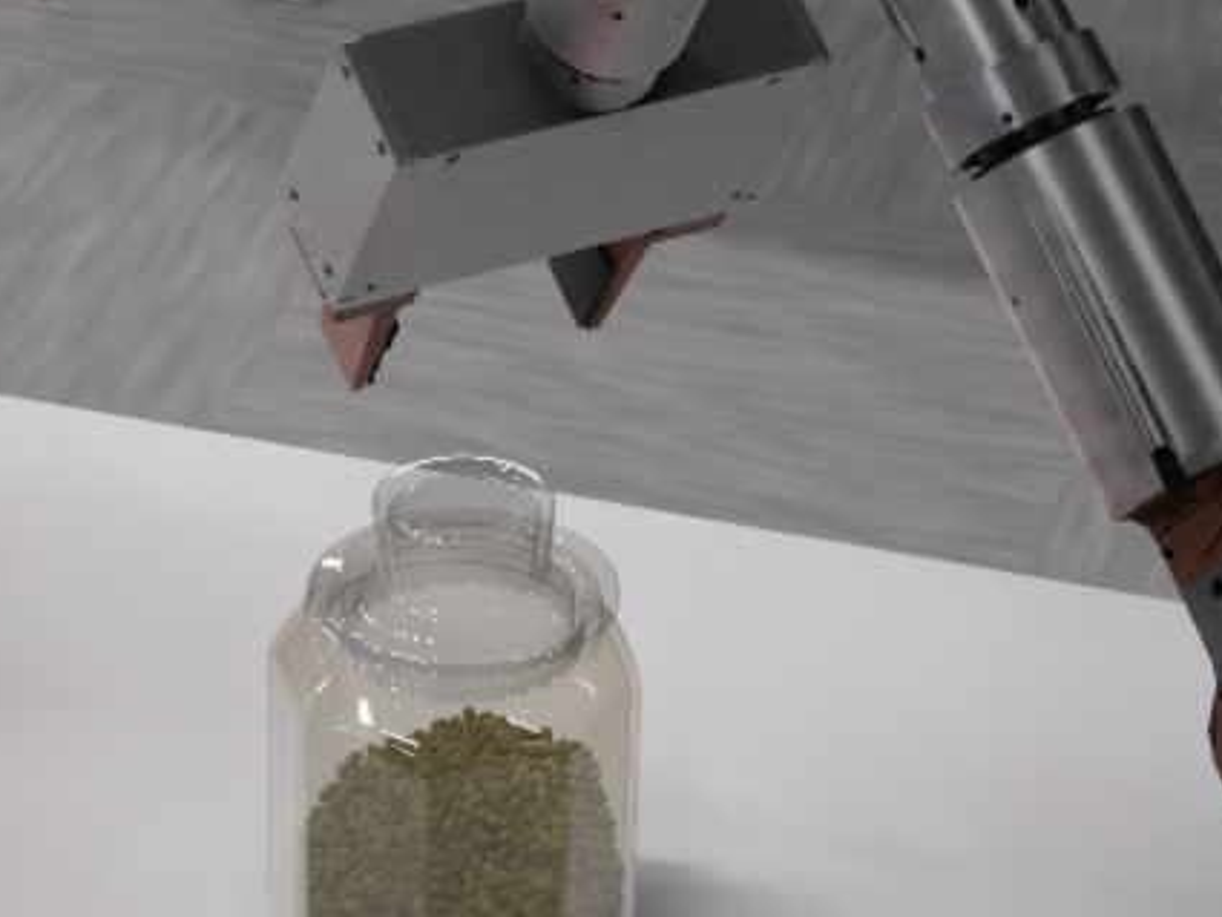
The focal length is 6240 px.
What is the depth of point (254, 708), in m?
2.202
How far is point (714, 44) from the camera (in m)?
1.825
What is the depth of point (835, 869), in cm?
213.5
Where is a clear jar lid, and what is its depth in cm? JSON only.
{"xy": [493, 541], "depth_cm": 195.0}
